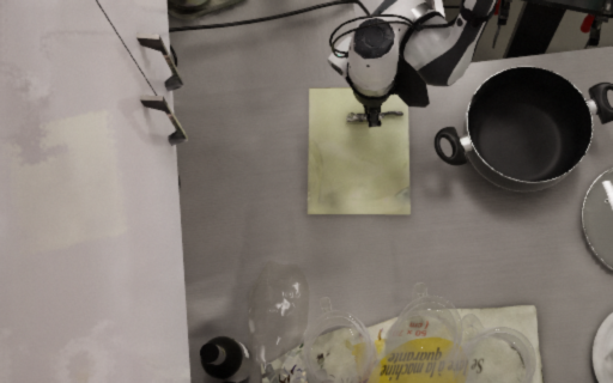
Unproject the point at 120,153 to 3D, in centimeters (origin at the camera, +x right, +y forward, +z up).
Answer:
(-19.6, 81.3, 4.0)

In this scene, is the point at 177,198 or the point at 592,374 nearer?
the point at 177,198

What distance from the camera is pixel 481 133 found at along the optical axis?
1614mm

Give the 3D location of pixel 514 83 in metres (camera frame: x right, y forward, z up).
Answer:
(0.432, 1.610, 0.226)

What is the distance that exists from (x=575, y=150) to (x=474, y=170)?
0.20 m

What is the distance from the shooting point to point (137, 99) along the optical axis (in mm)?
917

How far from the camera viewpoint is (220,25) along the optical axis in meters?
1.65

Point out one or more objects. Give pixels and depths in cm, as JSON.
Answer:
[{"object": "black pot", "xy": [516, 137], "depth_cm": 160.6}, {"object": "yellow sheet", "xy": [375, 174], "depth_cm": 160.3}, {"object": "clear cup", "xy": [408, 357], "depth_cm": 134.5}, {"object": "wine bottle", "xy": [234, 356], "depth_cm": 132.9}]

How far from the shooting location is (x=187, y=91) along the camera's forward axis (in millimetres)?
1681

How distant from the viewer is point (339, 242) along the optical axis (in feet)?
5.16

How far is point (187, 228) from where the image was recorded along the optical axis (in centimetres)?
159.8

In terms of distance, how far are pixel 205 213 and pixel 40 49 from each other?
1.01m

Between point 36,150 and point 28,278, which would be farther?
point 36,150

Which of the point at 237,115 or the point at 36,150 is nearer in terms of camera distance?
the point at 36,150

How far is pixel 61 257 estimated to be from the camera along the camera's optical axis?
60.3cm

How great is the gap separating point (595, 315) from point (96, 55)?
3.711 feet

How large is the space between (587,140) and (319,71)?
0.57 m

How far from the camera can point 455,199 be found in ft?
5.19
